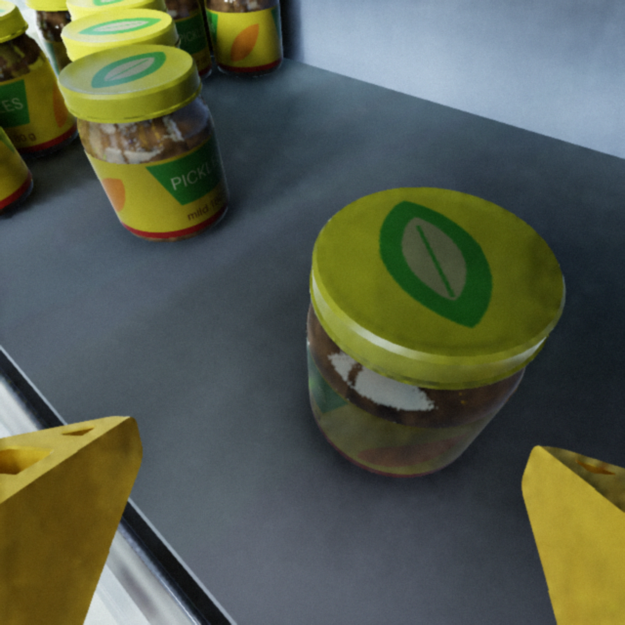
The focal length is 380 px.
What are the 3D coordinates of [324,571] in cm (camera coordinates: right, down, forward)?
(0.4, 8.4, 12.5)

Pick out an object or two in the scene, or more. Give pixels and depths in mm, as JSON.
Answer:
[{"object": "jar", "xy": [464, 270], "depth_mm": 96}]

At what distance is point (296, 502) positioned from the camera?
0.454ft

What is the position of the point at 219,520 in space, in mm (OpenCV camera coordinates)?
(-33, 73, 135)

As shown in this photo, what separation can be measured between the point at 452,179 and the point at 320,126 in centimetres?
11.8

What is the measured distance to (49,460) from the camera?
68mm

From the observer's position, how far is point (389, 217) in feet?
0.360

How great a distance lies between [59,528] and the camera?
0.222ft

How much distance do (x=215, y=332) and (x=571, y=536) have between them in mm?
151

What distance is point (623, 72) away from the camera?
9.75 inches

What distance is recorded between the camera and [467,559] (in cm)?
12.7

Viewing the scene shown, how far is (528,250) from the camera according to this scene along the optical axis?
100 millimetres

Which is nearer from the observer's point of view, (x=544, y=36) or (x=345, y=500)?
(x=345, y=500)

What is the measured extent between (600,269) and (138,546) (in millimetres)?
250

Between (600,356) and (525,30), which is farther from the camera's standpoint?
(525,30)

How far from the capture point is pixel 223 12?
0.331 meters

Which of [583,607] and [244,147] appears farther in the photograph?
[244,147]

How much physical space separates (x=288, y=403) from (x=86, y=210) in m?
0.191
